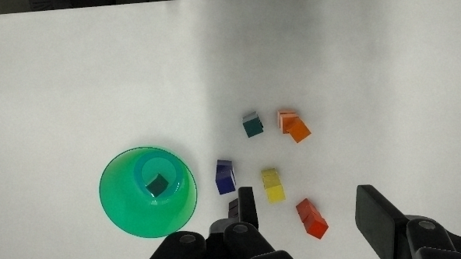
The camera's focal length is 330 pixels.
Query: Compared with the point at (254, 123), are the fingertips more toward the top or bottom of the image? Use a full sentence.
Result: The fingertips are closer to the bottom edge than the point at (254, 123).
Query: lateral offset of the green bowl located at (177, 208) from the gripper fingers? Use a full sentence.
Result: The left/right gap between the gripper fingers and the green bowl located at (177, 208) measures 4.8 inches left.
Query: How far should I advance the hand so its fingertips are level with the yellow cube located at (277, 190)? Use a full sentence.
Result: Looking down the gripper's axis, the fingertips are behind the yellow cube located at (277, 190) by 12.8 inches.
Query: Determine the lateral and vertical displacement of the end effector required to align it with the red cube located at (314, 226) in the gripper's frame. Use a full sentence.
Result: For a straight-on approach to the red cube located at (314, 226), shift the end effector 3.9 inches right and 7.8 inches down.
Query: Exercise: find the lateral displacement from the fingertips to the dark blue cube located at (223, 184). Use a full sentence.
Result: Lining my fingers up with the dark blue cube located at (223, 184) takes a sideways move of 1.7 inches left.
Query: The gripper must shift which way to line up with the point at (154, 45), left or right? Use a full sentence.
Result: In this image, the point at (154, 45) sits on the gripper's left.
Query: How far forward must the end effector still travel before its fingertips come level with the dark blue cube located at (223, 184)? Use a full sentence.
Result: Projected onto the approach axis, the distance from the fingertips to the dark blue cube located at (223, 184) comes to 12.8 inches.
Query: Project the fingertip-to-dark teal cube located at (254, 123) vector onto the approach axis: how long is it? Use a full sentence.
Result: The dark teal cube located at (254, 123) lies ahead of the gripper tips, along the gripper axis, by 13.7 inches.
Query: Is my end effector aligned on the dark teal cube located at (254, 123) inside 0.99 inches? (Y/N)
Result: N
